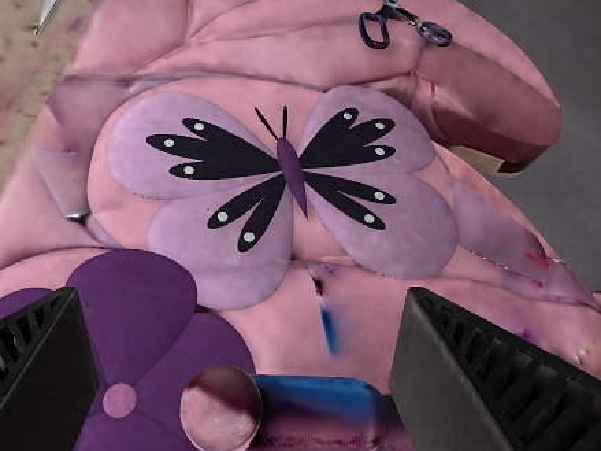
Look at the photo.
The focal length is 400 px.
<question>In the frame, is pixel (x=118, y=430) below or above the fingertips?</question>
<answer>below</answer>
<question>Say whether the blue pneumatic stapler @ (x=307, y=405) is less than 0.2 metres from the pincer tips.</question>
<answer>yes</answer>
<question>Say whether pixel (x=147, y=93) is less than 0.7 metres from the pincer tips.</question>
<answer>yes</answer>
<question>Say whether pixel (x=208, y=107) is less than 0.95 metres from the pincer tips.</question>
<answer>yes</answer>
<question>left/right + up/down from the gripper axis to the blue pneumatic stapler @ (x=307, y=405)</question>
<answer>right: 0.031 metres / down: 0.101 metres</answer>
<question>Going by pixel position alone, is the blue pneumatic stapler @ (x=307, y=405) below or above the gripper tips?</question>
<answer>below</answer>
